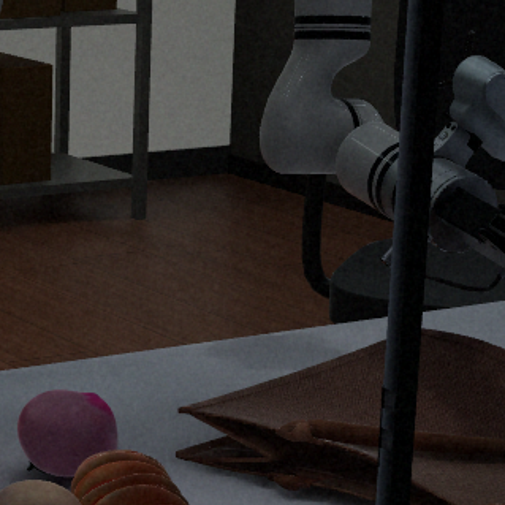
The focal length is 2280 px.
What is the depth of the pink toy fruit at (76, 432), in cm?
147.4
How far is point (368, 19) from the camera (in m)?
1.717
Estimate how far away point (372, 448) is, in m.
1.464
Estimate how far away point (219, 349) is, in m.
1.798
